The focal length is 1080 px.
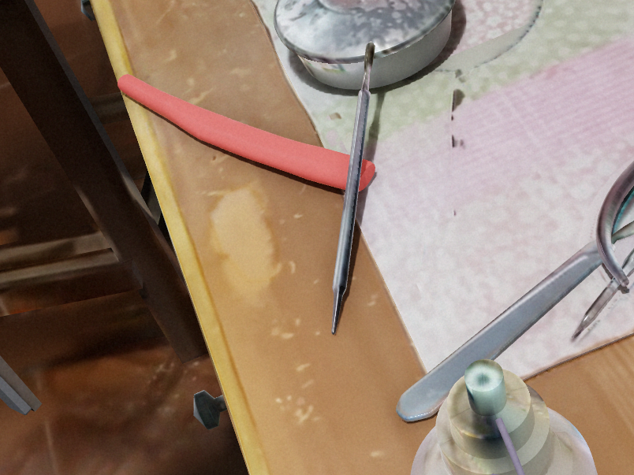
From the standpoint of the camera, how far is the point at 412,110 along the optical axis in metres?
0.50

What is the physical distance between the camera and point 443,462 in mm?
274

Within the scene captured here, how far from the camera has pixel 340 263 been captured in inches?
17.37

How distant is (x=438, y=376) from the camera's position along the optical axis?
0.40 metres

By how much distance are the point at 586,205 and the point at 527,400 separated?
0.20 metres

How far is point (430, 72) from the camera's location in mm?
518

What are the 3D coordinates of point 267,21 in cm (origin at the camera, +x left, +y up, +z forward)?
(2.6, 11.5, 58.0)

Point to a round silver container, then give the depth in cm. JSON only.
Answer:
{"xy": [328, 3], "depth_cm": 51.3}

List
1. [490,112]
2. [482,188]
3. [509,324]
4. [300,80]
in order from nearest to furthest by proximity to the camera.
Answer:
[509,324]
[482,188]
[490,112]
[300,80]

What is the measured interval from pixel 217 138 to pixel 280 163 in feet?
0.14

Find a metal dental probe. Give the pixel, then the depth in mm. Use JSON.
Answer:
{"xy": [337, 287], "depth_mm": 437}

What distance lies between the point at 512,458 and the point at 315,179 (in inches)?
10.26

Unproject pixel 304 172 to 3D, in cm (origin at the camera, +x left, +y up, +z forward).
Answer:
(0.5, 2.9, 48.4)

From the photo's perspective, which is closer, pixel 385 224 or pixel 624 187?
pixel 624 187

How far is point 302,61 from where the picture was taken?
20.91 inches

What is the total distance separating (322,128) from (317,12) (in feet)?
0.18

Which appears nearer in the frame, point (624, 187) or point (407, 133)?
point (624, 187)

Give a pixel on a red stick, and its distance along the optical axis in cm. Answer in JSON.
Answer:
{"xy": [333, 168], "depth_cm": 47.7}

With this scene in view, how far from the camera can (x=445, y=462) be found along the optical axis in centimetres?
26.9

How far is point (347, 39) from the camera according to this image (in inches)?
19.62

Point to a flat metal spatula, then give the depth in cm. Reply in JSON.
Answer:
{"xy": [527, 308], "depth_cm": 41.1}
